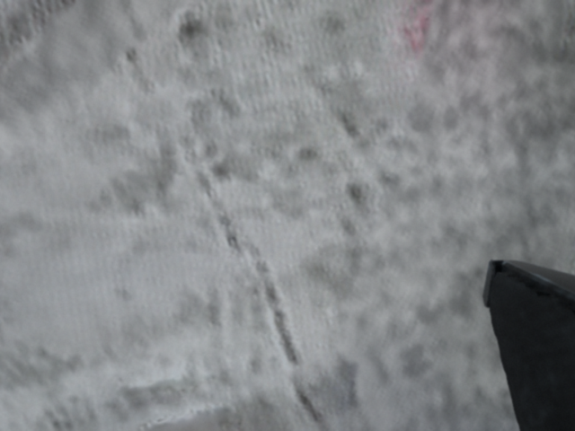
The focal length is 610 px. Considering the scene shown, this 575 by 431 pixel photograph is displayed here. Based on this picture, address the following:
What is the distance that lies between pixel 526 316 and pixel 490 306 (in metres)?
0.01

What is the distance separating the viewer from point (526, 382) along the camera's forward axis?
69 millimetres

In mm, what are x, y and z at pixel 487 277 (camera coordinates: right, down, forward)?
(26, 8, 81)

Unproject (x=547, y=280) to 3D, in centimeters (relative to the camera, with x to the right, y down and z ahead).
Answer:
(2.8, 0.7, 6.7)

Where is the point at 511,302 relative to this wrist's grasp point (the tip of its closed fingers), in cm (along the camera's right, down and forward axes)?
(4.1, 0.2, -0.9)

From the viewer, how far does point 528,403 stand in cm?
6.8

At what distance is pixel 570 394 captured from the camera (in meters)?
0.06

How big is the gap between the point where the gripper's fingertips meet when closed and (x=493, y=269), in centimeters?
4.1

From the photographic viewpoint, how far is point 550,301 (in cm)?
6.3

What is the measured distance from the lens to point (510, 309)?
2.88 inches

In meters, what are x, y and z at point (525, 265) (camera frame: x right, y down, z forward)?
(0.029, 0.006, 0.076)

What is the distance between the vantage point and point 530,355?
68 millimetres

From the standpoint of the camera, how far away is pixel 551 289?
0.212 ft

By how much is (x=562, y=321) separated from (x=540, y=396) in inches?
0.40

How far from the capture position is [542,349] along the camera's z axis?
6.5 cm

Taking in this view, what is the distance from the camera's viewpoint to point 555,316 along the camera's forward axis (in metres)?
0.06
